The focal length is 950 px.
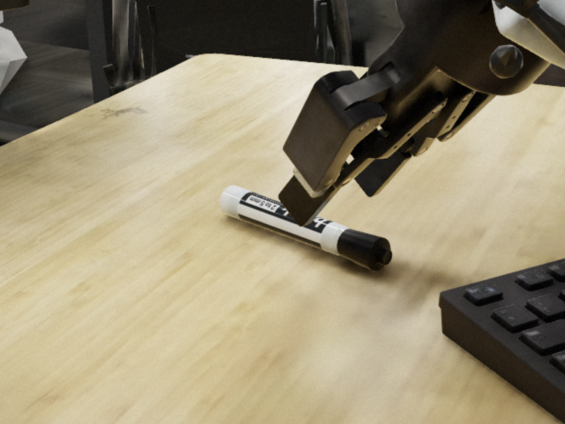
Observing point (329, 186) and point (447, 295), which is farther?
point (329, 186)

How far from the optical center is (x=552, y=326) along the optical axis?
0.40m

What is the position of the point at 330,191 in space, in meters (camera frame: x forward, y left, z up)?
(0.467, -0.024, 0.010)

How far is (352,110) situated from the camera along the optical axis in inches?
15.59

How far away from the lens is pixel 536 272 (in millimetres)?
442

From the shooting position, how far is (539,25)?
305mm

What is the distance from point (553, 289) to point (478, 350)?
52 millimetres

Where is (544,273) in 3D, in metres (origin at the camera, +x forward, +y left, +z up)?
(0.441, -0.122, -0.029)

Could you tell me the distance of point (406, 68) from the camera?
0.41 metres

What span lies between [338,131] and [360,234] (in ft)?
0.37

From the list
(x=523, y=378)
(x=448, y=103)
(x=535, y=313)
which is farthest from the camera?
(x=448, y=103)

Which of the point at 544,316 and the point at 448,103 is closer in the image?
the point at 544,316

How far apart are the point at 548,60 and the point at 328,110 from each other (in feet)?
0.34

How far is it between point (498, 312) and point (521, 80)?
0.10 meters

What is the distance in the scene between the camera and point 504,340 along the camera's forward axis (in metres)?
0.40

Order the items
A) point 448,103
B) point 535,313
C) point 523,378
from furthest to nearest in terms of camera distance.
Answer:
point 448,103
point 535,313
point 523,378

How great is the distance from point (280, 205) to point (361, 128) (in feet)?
0.48

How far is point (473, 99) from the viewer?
494mm

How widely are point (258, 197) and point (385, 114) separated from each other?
159 millimetres

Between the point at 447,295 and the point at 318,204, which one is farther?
the point at 318,204

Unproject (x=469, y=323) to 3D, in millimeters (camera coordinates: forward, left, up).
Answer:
(411, -81, -48)

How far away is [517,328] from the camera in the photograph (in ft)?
1.31

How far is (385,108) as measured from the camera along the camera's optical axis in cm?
42.4
